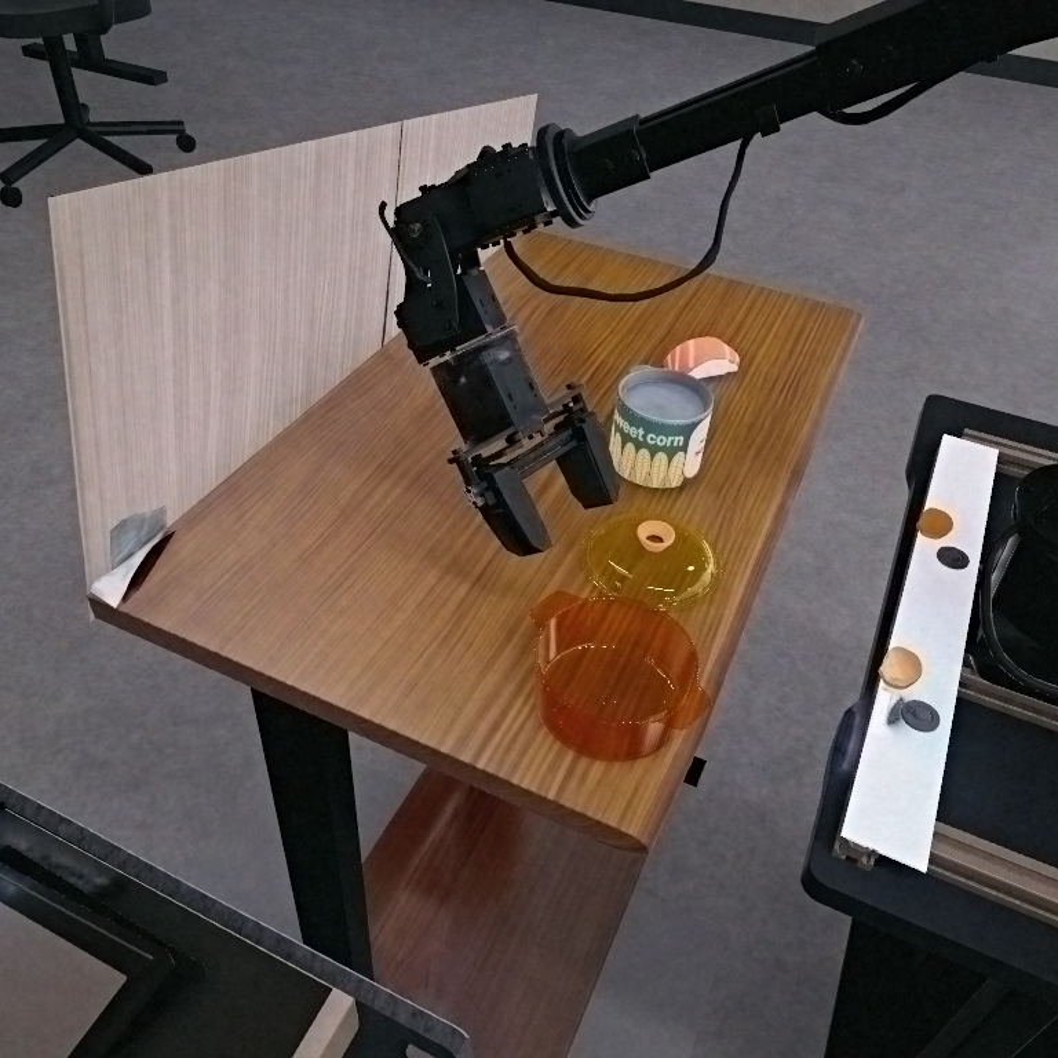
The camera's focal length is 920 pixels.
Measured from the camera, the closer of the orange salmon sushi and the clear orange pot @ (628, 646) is the clear orange pot.
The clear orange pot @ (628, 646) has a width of 8.4 cm.
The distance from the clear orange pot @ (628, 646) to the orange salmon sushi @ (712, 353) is 30.9 cm.
